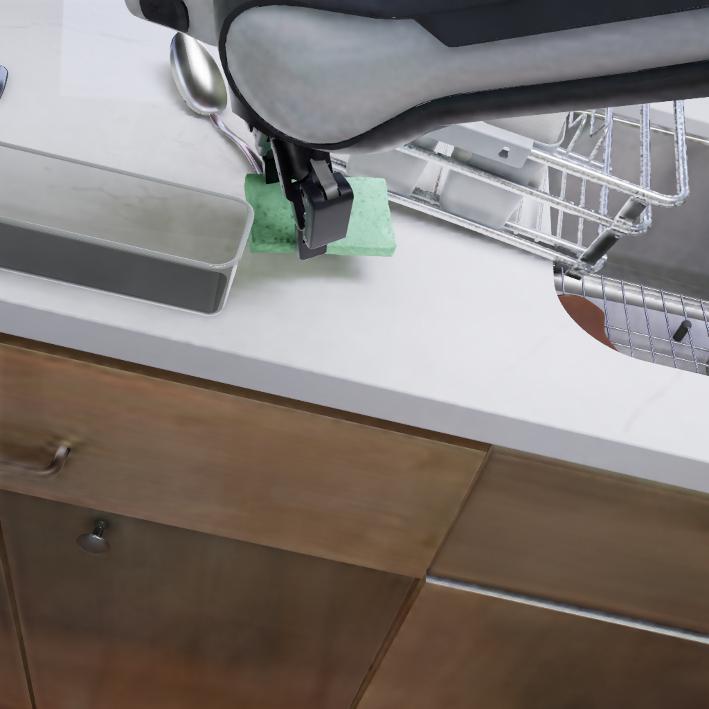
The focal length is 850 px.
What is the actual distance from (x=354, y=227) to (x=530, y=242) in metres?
0.178

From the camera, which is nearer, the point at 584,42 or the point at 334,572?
the point at 584,42

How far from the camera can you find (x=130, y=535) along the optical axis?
81.3cm

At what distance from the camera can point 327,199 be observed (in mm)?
522

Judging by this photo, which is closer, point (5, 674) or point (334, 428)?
point (334, 428)

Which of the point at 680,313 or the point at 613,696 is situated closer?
the point at 613,696

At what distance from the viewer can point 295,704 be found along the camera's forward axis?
104.9 cm

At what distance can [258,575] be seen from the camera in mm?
836

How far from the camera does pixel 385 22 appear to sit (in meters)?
0.287

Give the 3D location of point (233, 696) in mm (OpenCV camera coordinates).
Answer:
(-149, 424, 1057)

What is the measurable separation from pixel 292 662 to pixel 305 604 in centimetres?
14.0

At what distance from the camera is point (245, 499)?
28.62 inches

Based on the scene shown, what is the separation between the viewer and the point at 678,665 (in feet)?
2.814

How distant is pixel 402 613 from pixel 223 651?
0.751 ft

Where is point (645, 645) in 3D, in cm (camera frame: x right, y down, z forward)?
(28.6, 28.6, 83.7)

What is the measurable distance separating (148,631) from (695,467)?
627mm

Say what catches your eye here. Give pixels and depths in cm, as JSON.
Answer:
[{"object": "metal spoon", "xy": [195, 83], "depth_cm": 79.4}, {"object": "clear rectangular container", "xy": [190, 262], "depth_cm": 55.7}]

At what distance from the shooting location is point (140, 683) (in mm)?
1064
